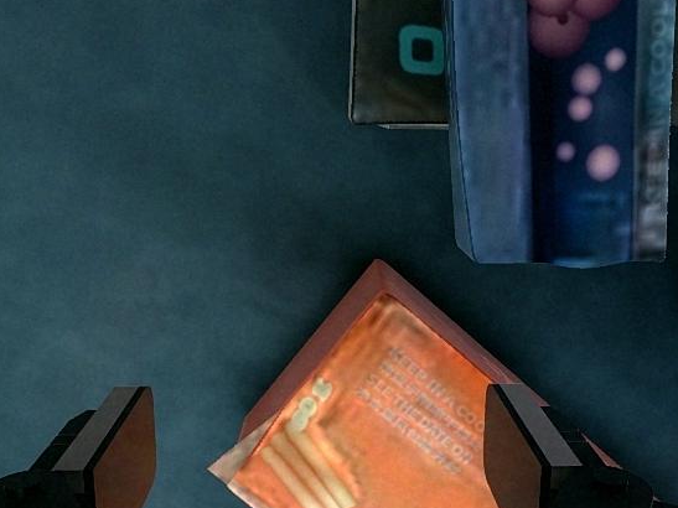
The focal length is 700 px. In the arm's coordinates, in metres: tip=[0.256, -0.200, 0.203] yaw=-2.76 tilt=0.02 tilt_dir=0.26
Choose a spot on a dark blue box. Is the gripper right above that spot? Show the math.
Dark blue box: at (536, 57)
Spot straight below the gripper: (329, 282)
Gap right in the image ≈ 0.047 m
Gap up in the image ≈ 0.077 m
Image right, in the arm's axes = (cos(yaw), sin(yaw)) = (cos(-2.76), sin(-2.76)) = (-0.928, -0.372)
Image up, in the arm's axes = (-sin(yaw), cos(yaw)) = (0.372, -0.928)
Move = gap right × image right + gap up × image up = 0.047 × (-0.928, -0.372) + 0.077 × (0.372, -0.928) = (-0.015, -0.089) m
Target = tip + move = (0.256, -0.200) + (-0.015, -0.089) = (0.241, -0.289) m
Length of the move = √((-0.015)² + (-0.089)²) = 0.090 m
Lined up (within 0.02 m)? 0.090 ≥ 0.02, so no
